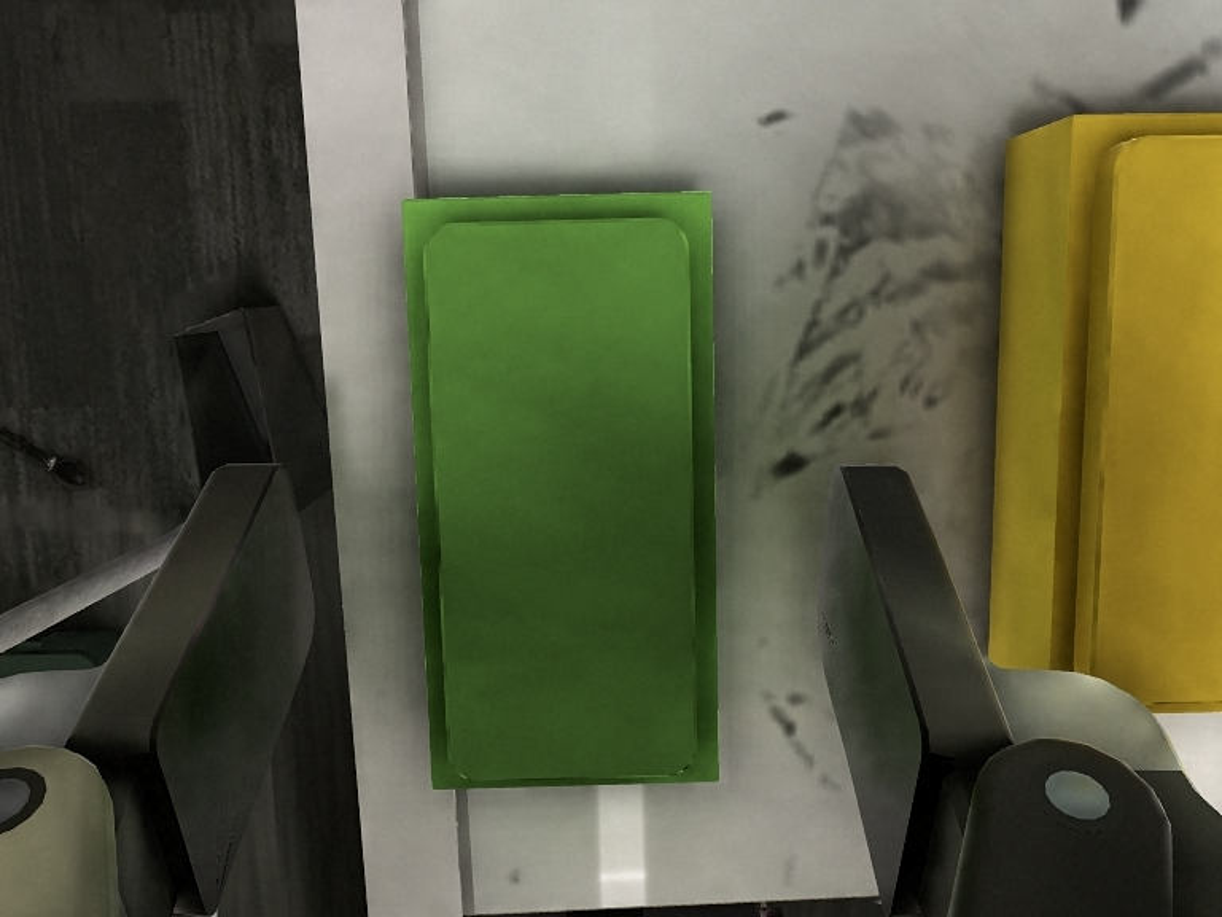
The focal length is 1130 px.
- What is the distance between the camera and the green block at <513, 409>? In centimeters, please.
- The green block at <513, 409> lies at roughly 11.5 cm from the camera.
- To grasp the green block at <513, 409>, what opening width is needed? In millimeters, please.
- The green block at <513, 409> is roughly 32 mm across.
